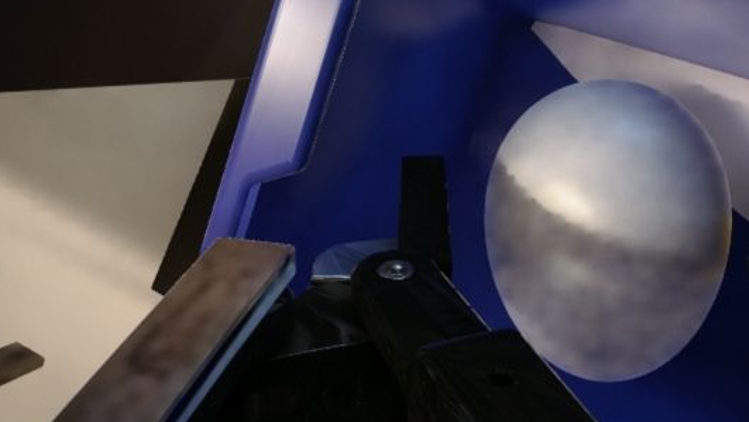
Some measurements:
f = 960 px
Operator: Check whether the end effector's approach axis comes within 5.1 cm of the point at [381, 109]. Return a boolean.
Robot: true
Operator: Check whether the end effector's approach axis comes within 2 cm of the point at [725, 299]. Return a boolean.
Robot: false
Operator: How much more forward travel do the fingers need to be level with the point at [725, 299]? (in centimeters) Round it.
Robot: 2 cm
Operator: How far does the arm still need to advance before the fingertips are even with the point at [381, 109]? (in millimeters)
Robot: 8 mm
